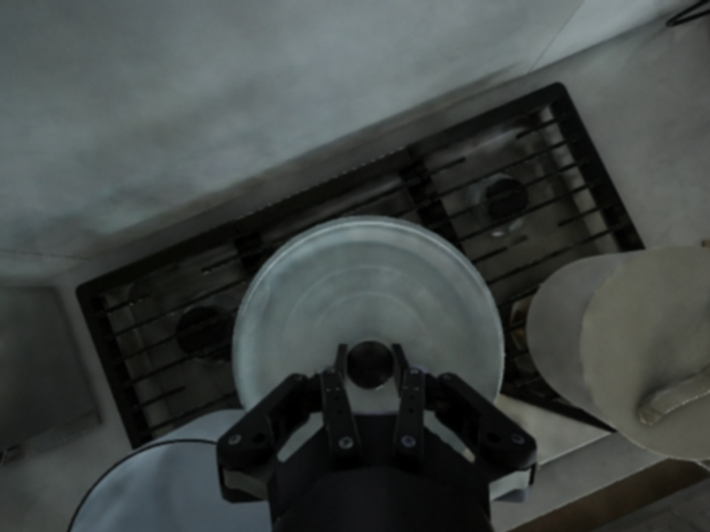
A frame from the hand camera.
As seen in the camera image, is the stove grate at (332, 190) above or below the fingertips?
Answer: Above.
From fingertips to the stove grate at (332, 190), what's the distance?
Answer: About 25.6 centimeters.
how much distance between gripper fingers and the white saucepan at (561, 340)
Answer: About 21.8 centimeters.
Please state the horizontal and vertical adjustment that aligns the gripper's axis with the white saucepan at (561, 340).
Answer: 20.5 centimeters to the right, 2.2 centimeters down.
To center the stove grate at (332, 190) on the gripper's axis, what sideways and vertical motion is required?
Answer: 4.7 centimeters to the left, 14.2 centimeters up.
